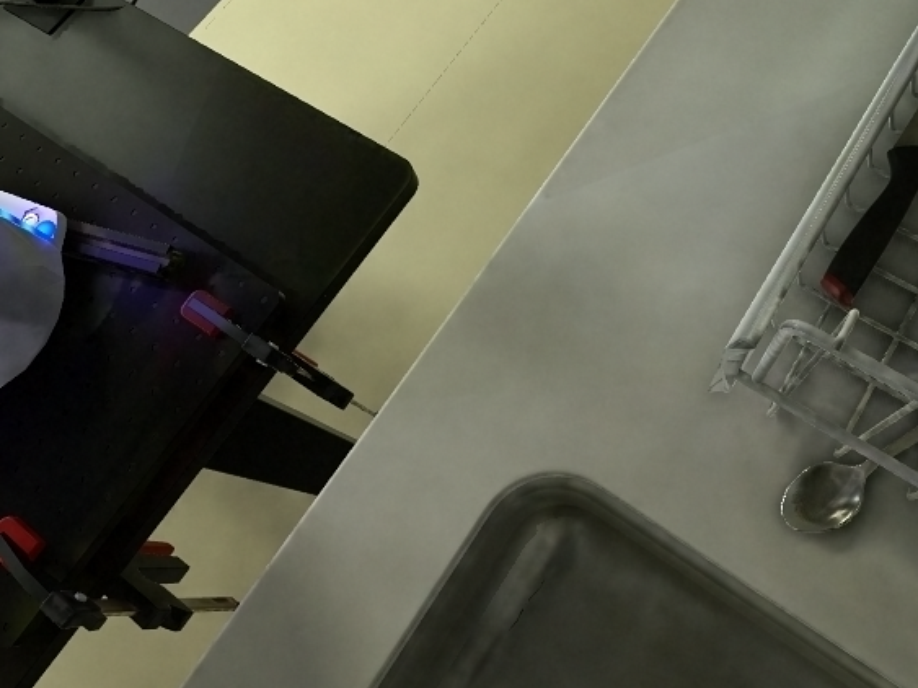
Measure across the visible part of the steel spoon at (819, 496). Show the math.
Real size ≈ 4.6 cm
Edge pixels: (782, 498), (863, 495)
Size in pixels = √((863 - 782)² + (498 - 495)²) = 81 px
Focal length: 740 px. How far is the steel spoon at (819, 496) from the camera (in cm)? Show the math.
Distance from the camera = focal length × real size / size in pixels = 740 × 4.6 / 81 = 42.0 cm
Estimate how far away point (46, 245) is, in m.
0.556
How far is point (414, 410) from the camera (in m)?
0.500
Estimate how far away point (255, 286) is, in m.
0.583
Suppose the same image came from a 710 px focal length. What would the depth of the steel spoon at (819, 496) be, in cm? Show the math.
Distance from the camera = focal length × real size / size in pixels = 710 × 4.6 / 81 = 40.3 cm
